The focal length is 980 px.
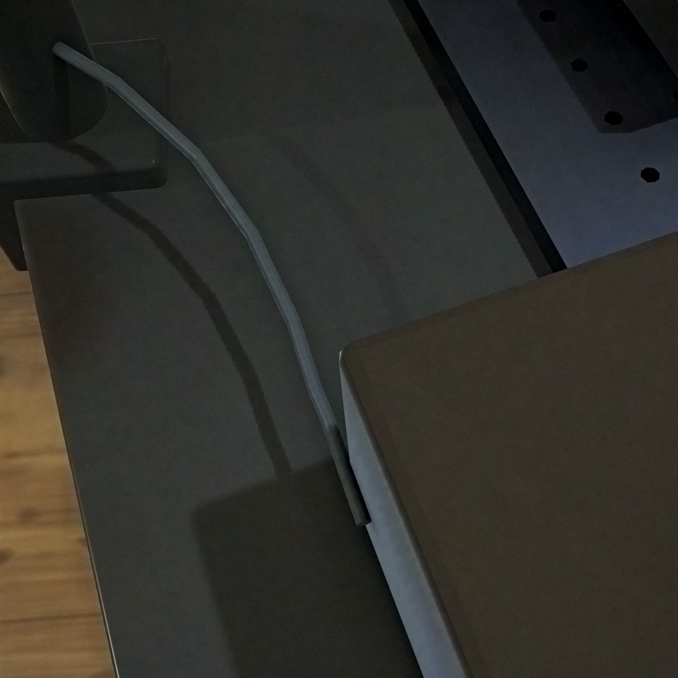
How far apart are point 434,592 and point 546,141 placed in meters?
0.188

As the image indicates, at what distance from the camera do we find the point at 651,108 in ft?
1.071

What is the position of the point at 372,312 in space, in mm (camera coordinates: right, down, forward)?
(11, -8, 309)

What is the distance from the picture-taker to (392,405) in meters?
0.195

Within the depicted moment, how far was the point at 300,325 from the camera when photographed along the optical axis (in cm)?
27.1

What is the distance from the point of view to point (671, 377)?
195 millimetres

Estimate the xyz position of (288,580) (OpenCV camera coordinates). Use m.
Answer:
(-0.014, 0.067, 0.270)

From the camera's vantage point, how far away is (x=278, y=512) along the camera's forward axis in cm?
27.9

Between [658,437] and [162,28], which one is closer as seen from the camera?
[658,437]

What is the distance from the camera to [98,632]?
45.03 inches

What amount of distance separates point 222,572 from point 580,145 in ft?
0.581

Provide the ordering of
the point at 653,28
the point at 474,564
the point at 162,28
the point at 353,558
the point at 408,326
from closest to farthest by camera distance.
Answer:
1. the point at 474,564
2. the point at 408,326
3. the point at 353,558
4. the point at 653,28
5. the point at 162,28

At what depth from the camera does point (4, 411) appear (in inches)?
50.64

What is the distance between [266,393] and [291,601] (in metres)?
0.064

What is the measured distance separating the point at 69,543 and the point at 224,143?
956 mm

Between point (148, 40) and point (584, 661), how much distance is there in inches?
10.60

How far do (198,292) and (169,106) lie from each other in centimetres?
8.1

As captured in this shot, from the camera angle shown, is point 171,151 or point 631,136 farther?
point 171,151

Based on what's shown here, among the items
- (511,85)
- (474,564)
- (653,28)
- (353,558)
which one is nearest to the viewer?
(474,564)

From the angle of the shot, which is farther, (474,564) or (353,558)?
(353,558)

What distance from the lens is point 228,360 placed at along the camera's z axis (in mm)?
303

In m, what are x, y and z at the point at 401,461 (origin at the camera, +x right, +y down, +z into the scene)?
(0.012, 0.024, 0.189)

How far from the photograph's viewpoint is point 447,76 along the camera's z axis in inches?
13.83
